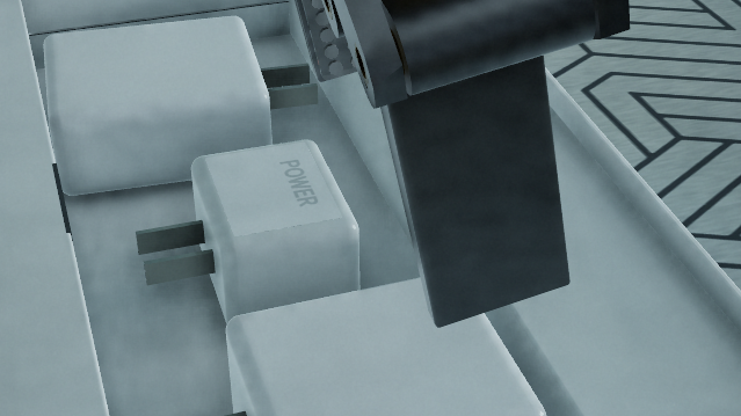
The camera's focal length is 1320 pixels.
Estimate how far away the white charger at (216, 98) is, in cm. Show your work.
Physical span: about 7.6 cm
Endpoints: (48, 116), (317, 88)
Apparent span = sqrt((317 - 48)^2 + (116 - 88)^2) = 270 px
Distance from the camera = focal length * physical span / apparent span = 1320 * 7.6 / 270 = 37.2 cm
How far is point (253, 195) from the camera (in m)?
0.308
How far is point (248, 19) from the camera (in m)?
0.429
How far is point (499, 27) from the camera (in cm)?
15.6
